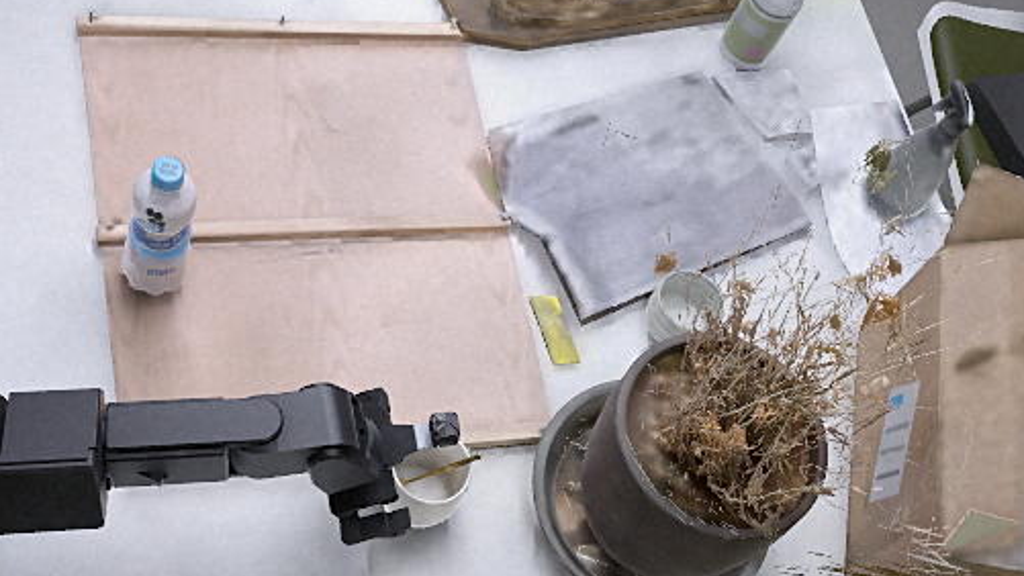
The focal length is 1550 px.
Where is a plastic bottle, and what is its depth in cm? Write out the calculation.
Position in the image: (142, 264)
Edges: (128, 229), (189, 237)
Size in pixels = √((189 − 128)² + (237 − 229)²) = 62 px
True size ≈ 6.0 cm
Depth = focal length × true size ÷ size in pixels = 1550 × 6.0 ÷ 62 = 150.0 cm
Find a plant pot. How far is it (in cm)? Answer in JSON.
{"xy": [653, 491], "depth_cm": 148.2}
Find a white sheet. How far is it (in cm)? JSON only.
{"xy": [773, 97], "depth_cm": 202.1}
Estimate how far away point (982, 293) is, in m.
1.68
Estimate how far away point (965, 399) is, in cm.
161.0
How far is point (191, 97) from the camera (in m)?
1.78
